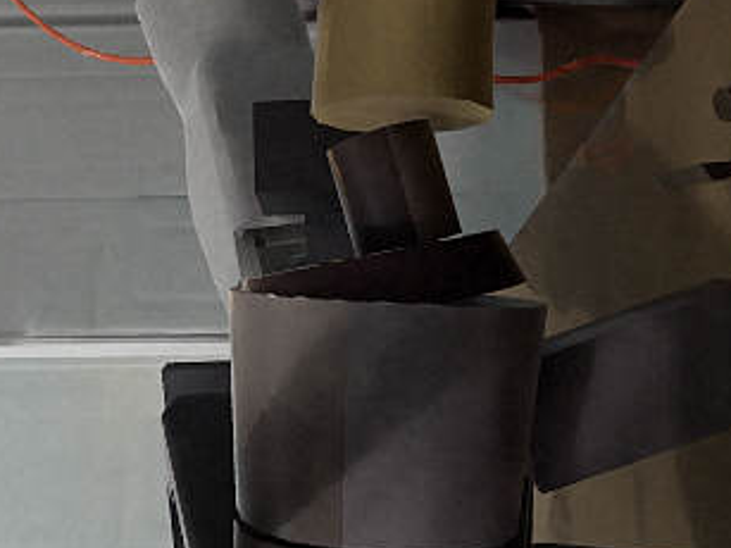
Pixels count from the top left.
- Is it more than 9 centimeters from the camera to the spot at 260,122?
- yes
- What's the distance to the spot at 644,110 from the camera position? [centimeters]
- 23 centimeters
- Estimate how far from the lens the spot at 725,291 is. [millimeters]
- 91 millimeters
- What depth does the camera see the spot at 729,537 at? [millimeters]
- 194 millimeters
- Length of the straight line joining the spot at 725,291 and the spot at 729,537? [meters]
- 0.14 meters
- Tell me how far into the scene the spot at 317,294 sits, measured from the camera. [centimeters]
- 8 centimeters
